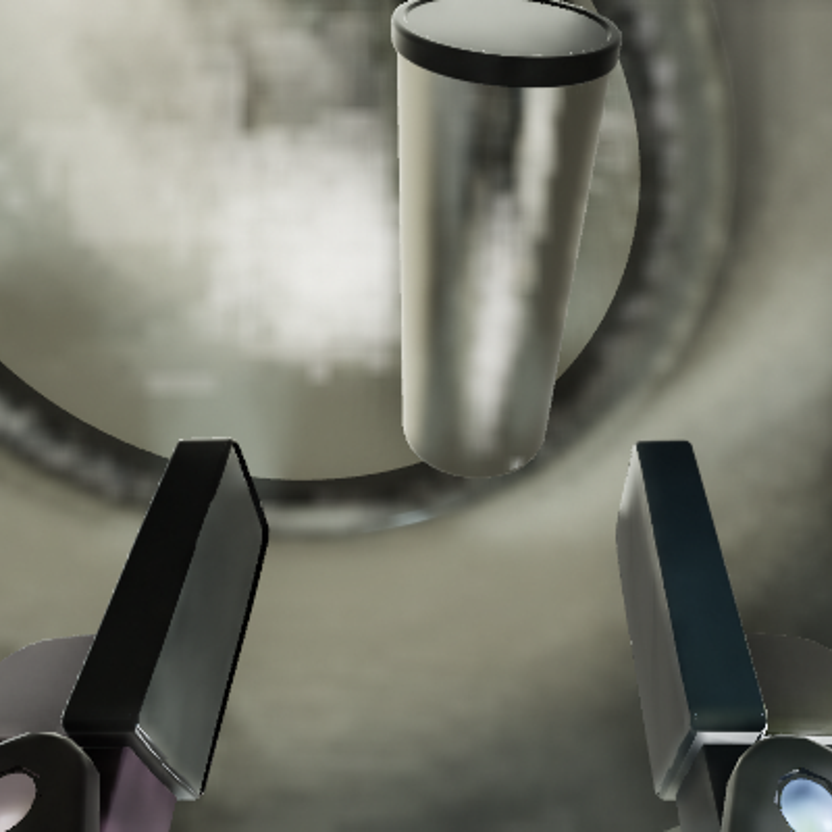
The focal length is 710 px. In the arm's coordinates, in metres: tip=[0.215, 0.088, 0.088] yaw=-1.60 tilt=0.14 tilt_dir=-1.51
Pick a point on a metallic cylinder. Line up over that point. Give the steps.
Metallic cylinder: at (477, 410)
Where the gripper would land: (424, 331)
Offset right in the image ≈ 0.008 m
Offset up in the image ≈ -0.015 m
Image right, in the arm's axes = (cos(yaw), sin(yaw)) = (cos(-1.60), sin(-1.60)) = (-0.029, -1.000)
Image up, in the arm's axes = (-sin(yaw), cos(yaw)) = (1.000, -0.029)
Move = offset right × image right + offset up × image up = 0.008 × (-0.029, -1.000) + (-0.015) × (1.000, -0.029) = (-0.015, -0.008) m
Target = tip + move = (0.215, 0.088) + (-0.015, -0.008) = (0.200, 0.080) m
Distance to move = √((-0.015)² + (-0.008)²) = 0.017 m
Lined up already (within 0.02 m)? 0.017 < 0.02, so yes
